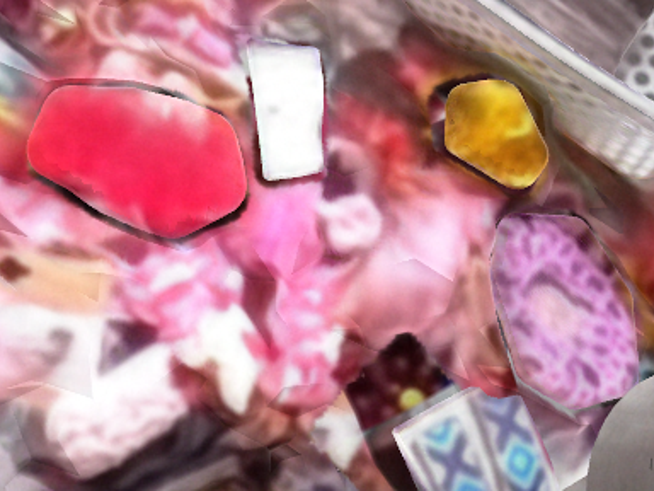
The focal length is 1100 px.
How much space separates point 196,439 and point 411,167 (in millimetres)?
173

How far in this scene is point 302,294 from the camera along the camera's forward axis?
1.580 ft

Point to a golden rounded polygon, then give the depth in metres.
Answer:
(496,137), 0.523 metres

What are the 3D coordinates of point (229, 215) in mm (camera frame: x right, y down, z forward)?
(-44, -13, 488)

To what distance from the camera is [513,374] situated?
0.500 m

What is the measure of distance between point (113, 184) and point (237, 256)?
66 millimetres

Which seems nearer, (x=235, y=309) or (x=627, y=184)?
(x=235, y=309)

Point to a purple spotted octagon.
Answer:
(569, 299)

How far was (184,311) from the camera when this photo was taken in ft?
1.513

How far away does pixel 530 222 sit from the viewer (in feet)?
1.777

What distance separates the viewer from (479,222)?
1.663 feet

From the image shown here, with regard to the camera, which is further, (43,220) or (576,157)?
(576,157)

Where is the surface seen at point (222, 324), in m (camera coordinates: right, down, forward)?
(-0.046, 0.035, 0.479)

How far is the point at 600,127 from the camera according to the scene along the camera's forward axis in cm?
55.7

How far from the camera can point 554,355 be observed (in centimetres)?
50.0

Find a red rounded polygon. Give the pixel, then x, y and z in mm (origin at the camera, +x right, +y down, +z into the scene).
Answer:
(72,145), at (-107, -42, 459)

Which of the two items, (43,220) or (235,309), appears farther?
(235,309)

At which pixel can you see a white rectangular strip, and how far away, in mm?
(288, 72), 539 mm

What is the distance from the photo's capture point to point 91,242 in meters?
0.456

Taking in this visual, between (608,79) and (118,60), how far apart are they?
0.224 m

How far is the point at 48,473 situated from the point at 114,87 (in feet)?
0.543
